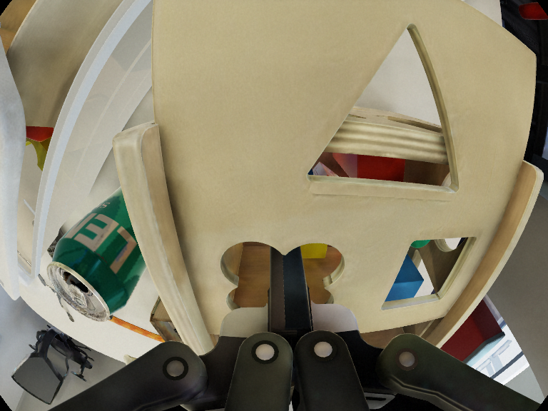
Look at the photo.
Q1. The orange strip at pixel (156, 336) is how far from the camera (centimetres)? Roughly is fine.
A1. 33 centimetres

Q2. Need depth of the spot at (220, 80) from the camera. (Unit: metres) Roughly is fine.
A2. 0.04 metres

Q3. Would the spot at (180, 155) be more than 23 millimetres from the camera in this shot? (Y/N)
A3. Y

